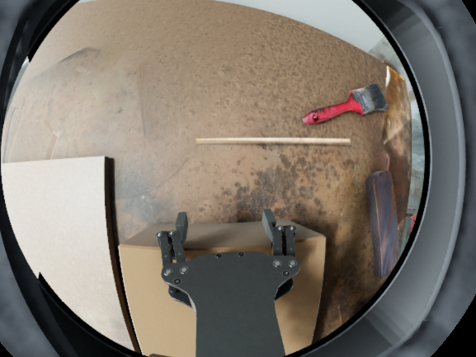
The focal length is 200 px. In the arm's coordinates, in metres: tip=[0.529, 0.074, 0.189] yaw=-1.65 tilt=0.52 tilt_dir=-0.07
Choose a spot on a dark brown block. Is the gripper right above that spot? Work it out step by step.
Dark brown block: at (378, 207)
Spot straight below the gripper: (221, 207)
Error right in the picture ≈ 0.265 m
Error up in the picture ≈ -0.021 m
Picture right, in the arm's axes = (cos(yaw), sin(yaw)) = (cos(-1.65), sin(-1.65)) = (-0.079, -0.997)
Picture up, in the arm's axes = (-sin(yaw), cos(yaw)) = (0.997, -0.079)
Move = error right × picture right + error up × picture up = 0.265 × (-0.079, -0.997) + (-0.021) × (0.997, -0.079) = (-0.042, -0.263) m
Target = tip + move = (0.529, 0.074) + (-0.042, -0.263) = (0.487, -0.189) m
Distance to move = √((-0.042)² + (-0.263)²) = 0.266 m
Lined up (within 0.02 m)? 0.266 ≥ 0.02, so no
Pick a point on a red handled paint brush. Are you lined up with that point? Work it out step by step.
Red handled paint brush: at (358, 97)
Spot straight below the gripper: (221, 207)
Error right in the picture ≈ 0.255 m
Error up in the picture ≈ 0.178 m
Picture right, in the arm's axes = (cos(yaw), sin(yaw)) = (cos(-1.65), sin(-1.65)) = (-0.079, -0.997)
Picture up, in the arm's axes = (-sin(yaw), cos(yaw)) = (0.997, -0.079)
Move = error right × picture right + error up × picture up = 0.255 × (-0.079, -0.997) + 0.178 × (0.997, -0.079) = (0.157, -0.268) m
Target = tip + move = (0.529, 0.074) + (0.157, -0.268) = (0.686, -0.194) m
Distance to move = √(0.157² + (-0.268)²) = 0.311 m
Lined up (within 0.02 m)? 0.311 ≥ 0.02, so no
